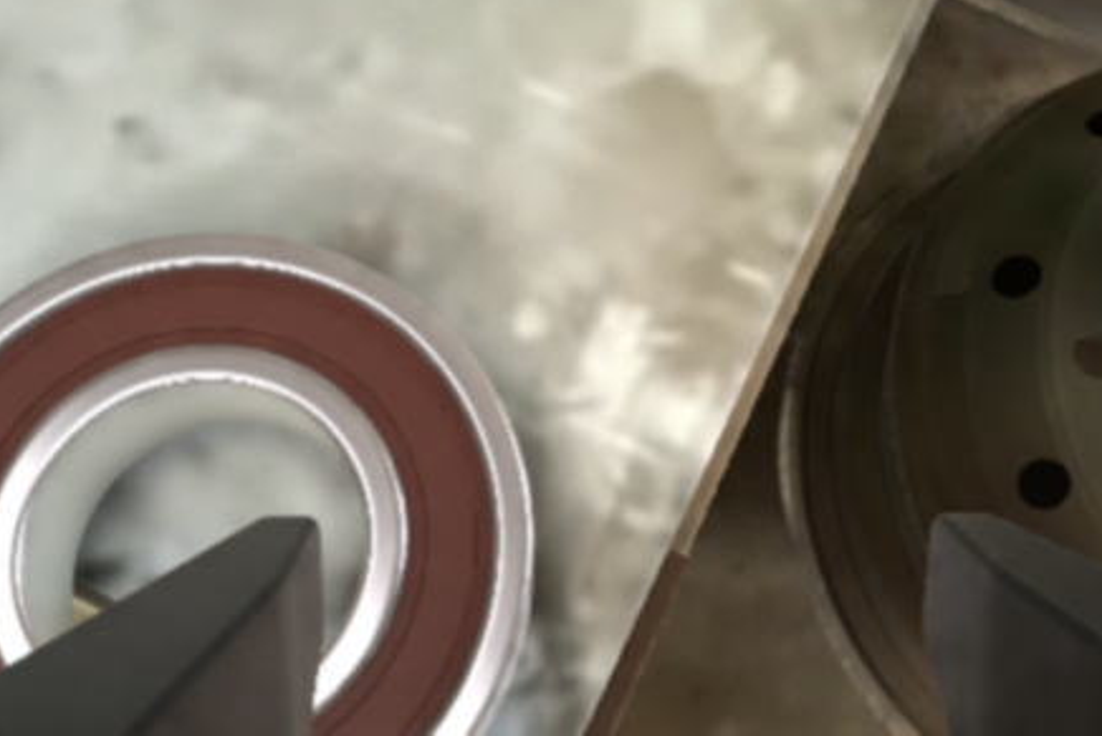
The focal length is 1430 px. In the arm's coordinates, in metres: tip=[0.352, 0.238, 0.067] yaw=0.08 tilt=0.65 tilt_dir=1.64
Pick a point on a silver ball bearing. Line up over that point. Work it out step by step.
Silver ball bearing: pixel (296, 340)
Going straight down, the gripper lands at: (570, 699)
Gap right in the picture ~ -0.044 m
Gap up in the picture ~ 0.054 m
Picture right, in the arm's axes = (cos(yaw), sin(yaw)) = (cos(0.08), sin(0.08)) = (0.997, 0.080)
Picture up, in the arm's axes = (-sin(yaw), cos(yaw)) = (-0.080, 0.997)
Move = gap right * picture right + gap up * picture up = -0.044 * (0.997, 0.080) + 0.054 * (-0.080, 0.997) = (-0.048, 0.050) m
New position = tip + move = (0.352, 0.238) + (-0.048, 0.050) = (0.304, 0.288) m
Distance to move = sqrt((-0.048)**2 + 0.050**2) = 0.069 m
Already lined up (within 0.02 m)? 0.069 >= 0.02, so no
